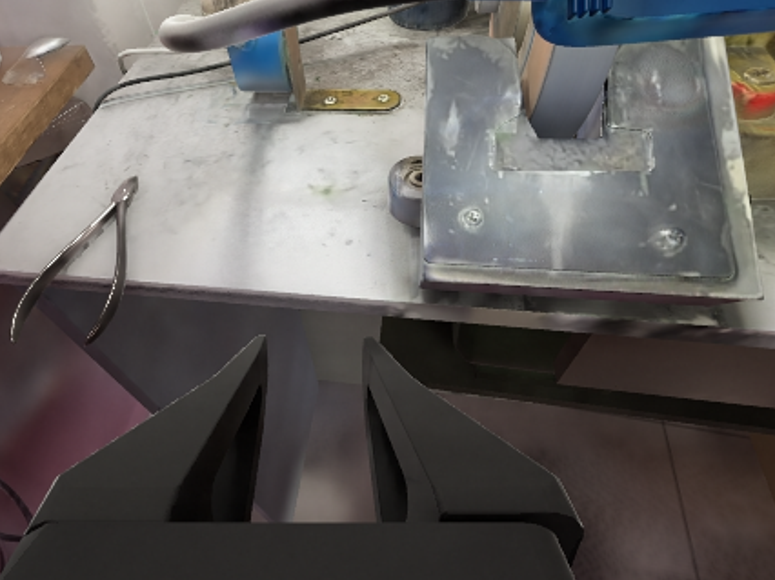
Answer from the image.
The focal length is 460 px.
In the wrist camera image, pointing straight at the blue gooseneck lamp near (259, 64) requires the gripper to move up.
The axial distance from the jaws to the blue gooseneck lamp near (259, 64) is 0.175 metres.
Before approaching the point at (768, 377), the arm must first move 0.242 metres right and 0.082 metres down.
Distance from the fingertips to the metal nippers near (39, 288): 0.150 metres.
In the wrist view, the vertical jog that puts the tool tip in line with the point at (492, 182) is 0.036 metres up.
The TCP must translate sideways to align with the blue gooseneck lamp near (259, 64), by 0.034 metres left.
